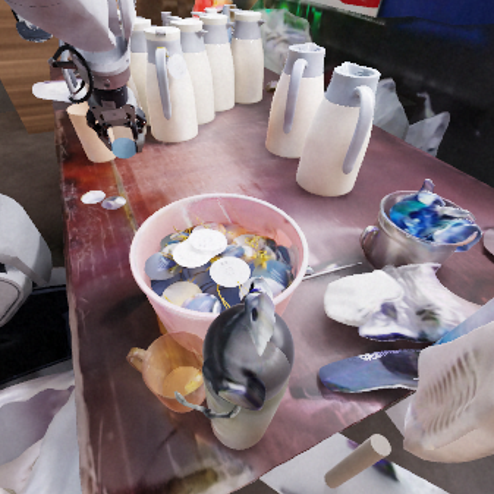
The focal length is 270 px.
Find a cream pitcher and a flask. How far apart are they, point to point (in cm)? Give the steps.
Cream pitcher: at (321, 173), depth ~ 62.1 cm
Flask: at (238, 359), depth ~ 16.0 cm
Difference in the image plane ~ 35.4 cm
Depth difference = 62.1 - 16.0 = 46.1 cm
Straight-line distance = sqrt(difference in the image plane**2 + depth difference**2) = sqrt(35.4**2 + 46.1**2) = 58.1 cm
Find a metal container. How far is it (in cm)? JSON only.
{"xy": [387, 236], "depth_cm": 45.7}
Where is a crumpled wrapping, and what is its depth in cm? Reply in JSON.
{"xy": [417, 317], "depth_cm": 39.1}
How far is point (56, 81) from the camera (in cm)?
116.2
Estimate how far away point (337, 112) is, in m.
0.541
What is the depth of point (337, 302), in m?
0.400
